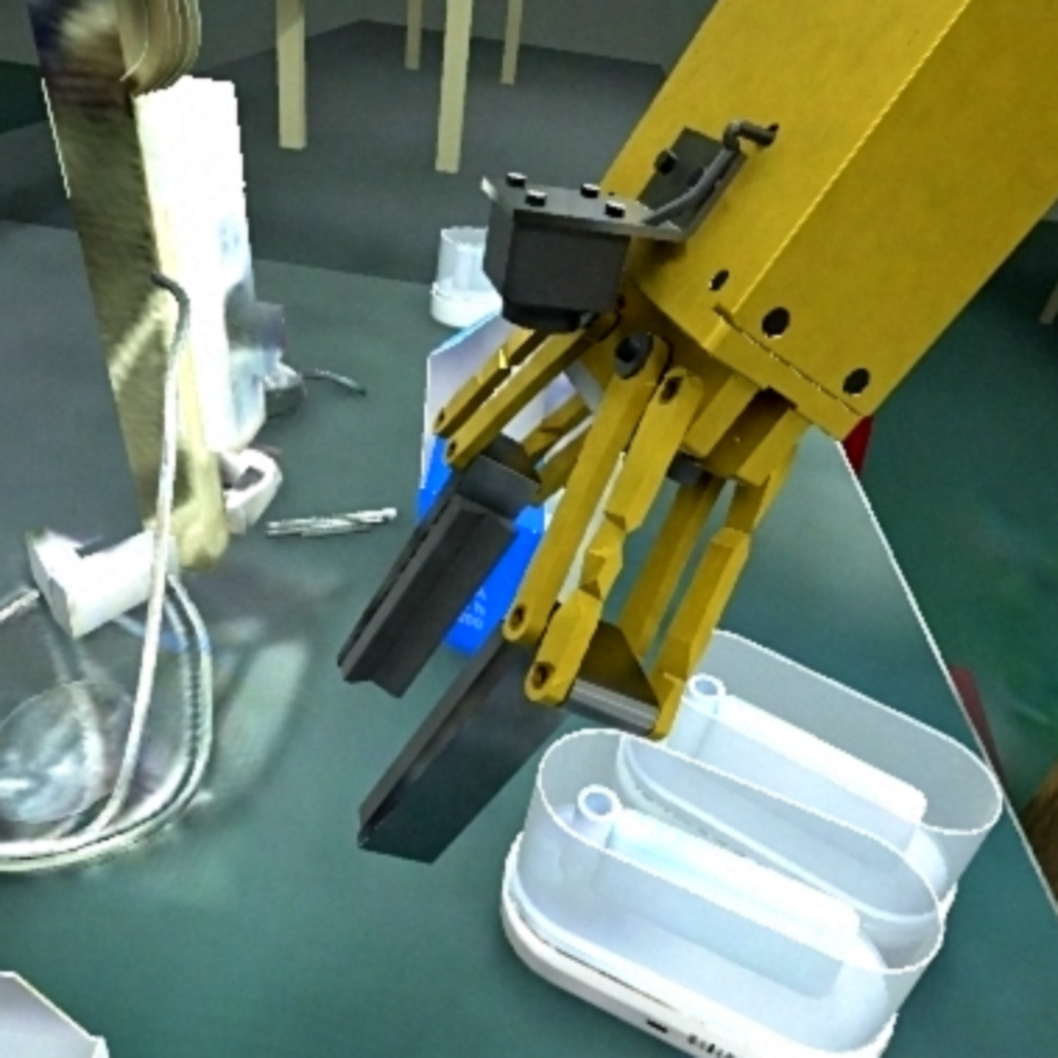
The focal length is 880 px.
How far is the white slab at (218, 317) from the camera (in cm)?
49.4
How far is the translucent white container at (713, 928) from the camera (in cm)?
32.8
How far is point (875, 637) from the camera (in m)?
0.646
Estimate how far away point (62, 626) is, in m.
0.548
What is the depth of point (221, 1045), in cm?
36.4
